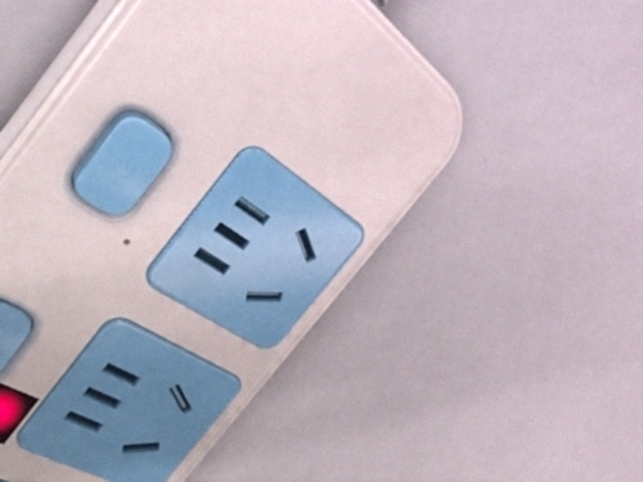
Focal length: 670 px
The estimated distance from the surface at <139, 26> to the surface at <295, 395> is 0.116 meters.
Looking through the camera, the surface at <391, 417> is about 0.209 meters away.
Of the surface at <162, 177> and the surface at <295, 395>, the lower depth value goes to the surface at <162, 177>.
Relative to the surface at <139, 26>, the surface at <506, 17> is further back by 0.057 meters.
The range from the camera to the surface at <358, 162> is 0.135 meters.
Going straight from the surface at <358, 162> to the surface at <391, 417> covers 0.103 meters.
